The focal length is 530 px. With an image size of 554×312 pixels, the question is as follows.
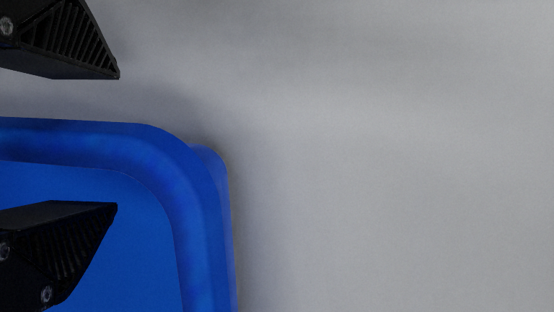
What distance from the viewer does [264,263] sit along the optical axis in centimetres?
24.3

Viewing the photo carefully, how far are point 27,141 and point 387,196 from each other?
0.136m

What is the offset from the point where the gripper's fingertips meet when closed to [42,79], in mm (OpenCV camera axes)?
(-42, -31, 57)

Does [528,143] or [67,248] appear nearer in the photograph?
[67,248]

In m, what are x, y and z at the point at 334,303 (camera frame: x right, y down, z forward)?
(0.026, 0.067, 0.238)

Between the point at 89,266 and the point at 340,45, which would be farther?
the point at 89,266

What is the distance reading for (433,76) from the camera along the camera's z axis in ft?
0.650

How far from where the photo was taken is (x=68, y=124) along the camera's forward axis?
16.2 centimetres

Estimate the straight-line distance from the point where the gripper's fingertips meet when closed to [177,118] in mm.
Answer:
50

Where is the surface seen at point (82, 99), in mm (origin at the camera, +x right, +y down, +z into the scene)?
(-91, -26, 246)

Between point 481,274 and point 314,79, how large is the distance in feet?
0.343

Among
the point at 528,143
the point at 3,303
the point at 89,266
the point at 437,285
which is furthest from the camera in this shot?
the point at 89,266

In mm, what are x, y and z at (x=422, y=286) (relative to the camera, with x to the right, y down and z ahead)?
(62, 55, 223)

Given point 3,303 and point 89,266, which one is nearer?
point 3,303

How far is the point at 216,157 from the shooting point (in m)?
0.217

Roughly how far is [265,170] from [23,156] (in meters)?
0.099

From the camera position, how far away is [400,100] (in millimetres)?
204

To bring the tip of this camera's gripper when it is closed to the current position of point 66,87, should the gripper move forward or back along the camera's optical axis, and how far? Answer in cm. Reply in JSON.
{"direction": "forward", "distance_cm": 5.4}

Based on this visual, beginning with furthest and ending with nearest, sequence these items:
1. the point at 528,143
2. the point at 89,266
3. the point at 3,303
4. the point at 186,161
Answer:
the point at 89,266, the point at 528,143, the point at 186,161, the point at 3,303

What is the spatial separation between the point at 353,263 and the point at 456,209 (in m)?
0.050

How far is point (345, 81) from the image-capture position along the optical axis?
208 mm

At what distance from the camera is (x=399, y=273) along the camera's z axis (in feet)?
0.737

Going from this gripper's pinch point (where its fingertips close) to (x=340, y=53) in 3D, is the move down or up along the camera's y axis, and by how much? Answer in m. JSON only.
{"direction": "up", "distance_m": 0.035}

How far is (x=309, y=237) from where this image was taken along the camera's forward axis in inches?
9.15

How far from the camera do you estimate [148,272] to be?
0.260m

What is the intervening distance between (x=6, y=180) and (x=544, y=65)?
25.2 cm

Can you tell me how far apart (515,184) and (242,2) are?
0.420ft
